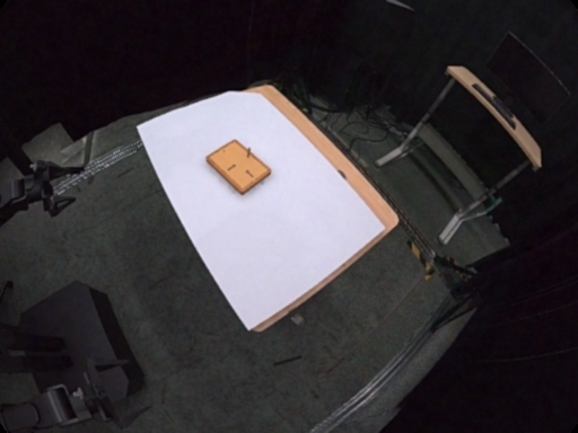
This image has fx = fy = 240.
* **camera-nearest of pixel (338, 179) and the white board at (261, 255):** The white board at (261, 255)
* **pixel (133, 149) range from camera:** 147 cm
* **camera-to-pixel (299, 105) distance:** 201 cm
* **pixel (332, 395) distance to camera:** 107 cm
* **pixel (261, 309) distance to camera:** 55 cm
* **range to pixel (252, 339):** 115 cm
* **pixel (84, 130) depth (from camera):** 143 cm
